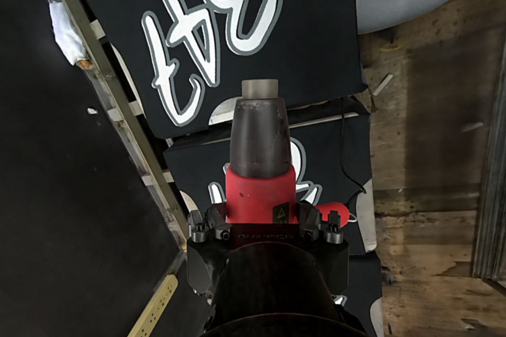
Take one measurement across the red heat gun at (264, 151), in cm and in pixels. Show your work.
Actual size ≈ 5.6 cm
Endpoints: (230, 153), (291, 150)
Size in the image = √((291 - 230)² + (153 - 150)²) = 61 px
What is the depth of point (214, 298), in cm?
7.1
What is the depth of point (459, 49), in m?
0.917
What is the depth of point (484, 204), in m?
1.147
